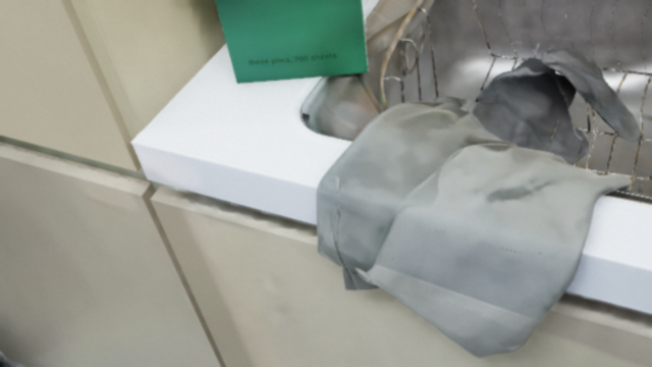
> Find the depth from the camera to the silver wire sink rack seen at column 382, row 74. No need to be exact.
60 centimeters
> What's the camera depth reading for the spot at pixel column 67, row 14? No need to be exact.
50 centimeters
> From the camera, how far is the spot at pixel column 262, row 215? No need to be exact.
61 centimeters
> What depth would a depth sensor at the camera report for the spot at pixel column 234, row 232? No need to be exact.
63 centimeters
